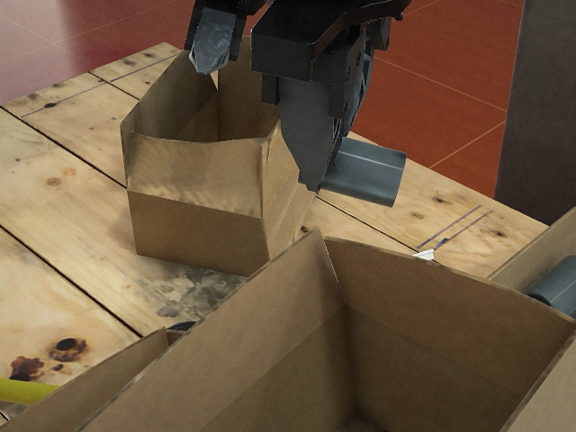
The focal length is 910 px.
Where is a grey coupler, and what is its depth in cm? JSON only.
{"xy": [375, 173], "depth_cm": 43.4}
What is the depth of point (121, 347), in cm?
65.3
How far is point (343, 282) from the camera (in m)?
0.389
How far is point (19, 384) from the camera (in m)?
0.588
